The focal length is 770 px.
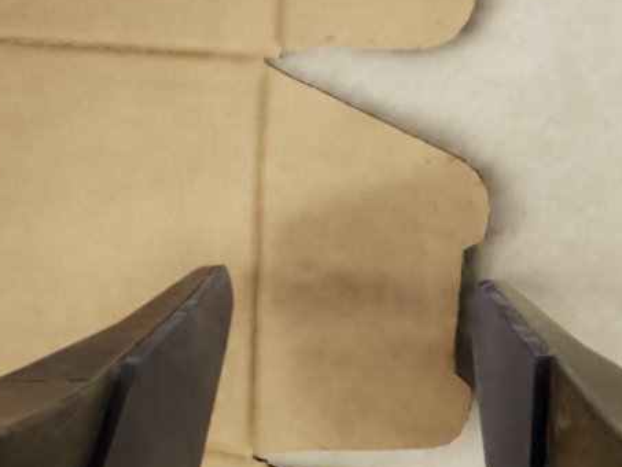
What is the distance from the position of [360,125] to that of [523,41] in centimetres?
3.4

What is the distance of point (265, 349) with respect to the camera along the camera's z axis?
0.17 metres

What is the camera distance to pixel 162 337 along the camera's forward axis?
10.7 centimetres

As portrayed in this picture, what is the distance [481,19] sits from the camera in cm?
14.4

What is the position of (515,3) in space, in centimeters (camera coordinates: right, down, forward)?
(3.8, -4.3, 14.2)

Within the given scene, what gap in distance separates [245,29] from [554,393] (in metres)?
0.09

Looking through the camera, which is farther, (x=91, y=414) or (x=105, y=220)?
(x=105, y=220)

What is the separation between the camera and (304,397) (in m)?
0.17

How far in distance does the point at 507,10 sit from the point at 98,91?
0.284 ft

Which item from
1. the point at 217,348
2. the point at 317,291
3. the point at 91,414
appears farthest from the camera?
the point at 317,291

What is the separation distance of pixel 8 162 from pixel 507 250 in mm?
112

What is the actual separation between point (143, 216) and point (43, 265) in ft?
0.10

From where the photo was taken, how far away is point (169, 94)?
162mm

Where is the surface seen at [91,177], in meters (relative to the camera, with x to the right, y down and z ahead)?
(-0.049, -0.012, 0.172)

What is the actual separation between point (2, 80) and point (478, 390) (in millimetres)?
121

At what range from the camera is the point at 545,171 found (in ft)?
0.49

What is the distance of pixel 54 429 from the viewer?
7.8 centimetres

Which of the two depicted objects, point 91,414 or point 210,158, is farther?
point 210,158

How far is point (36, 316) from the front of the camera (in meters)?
0.19

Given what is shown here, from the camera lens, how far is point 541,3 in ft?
0.46

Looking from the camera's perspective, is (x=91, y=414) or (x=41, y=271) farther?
(x=41, y=271)

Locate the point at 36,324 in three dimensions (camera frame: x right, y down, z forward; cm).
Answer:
(-6.6, 2.2, 18.6)

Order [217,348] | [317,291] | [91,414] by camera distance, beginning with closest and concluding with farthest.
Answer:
[91,414] → [217,348] → [317,291]
